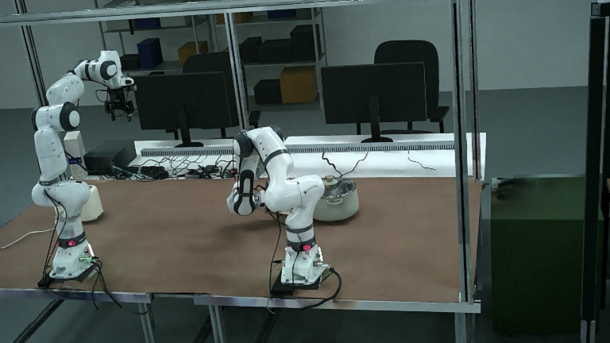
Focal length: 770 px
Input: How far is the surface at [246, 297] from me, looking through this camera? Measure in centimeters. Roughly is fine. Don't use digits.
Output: three hundred nine centimetres
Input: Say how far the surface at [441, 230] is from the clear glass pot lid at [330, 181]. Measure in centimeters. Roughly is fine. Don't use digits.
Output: fifty-seven centimetres
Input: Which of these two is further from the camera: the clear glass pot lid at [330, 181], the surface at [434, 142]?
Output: the surface at [434, 142]
